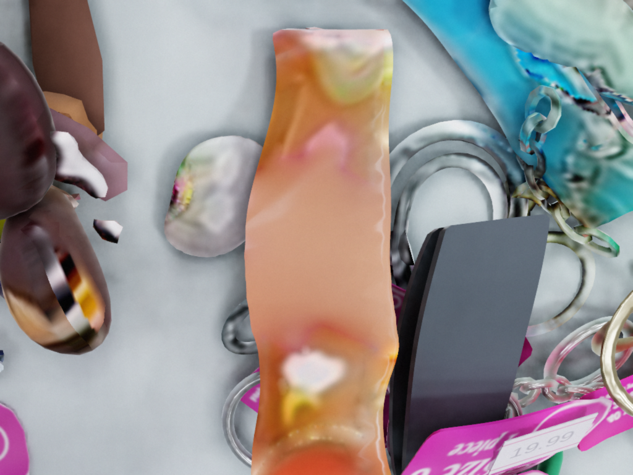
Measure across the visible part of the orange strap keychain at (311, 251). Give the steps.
Actual size ≈ 2.6 cm
Opposite edges: (244, 253), (389, 250)
Size in pixels = sqrt((389 - 244)^2 + (253 - 250)^2) = 145 px
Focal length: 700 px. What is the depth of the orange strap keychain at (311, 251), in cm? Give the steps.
Distance = focal length * actual size / size in pixels = 700 * 2.6 / 145 = 12.6 cm
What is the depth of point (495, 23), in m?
0.122
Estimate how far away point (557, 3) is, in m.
0.120
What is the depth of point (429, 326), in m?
0.124
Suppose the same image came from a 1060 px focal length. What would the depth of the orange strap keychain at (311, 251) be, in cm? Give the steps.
Distance = focal length * actual size / size in pixels = 1060 * 2.6 / 145 = 19.0 cm
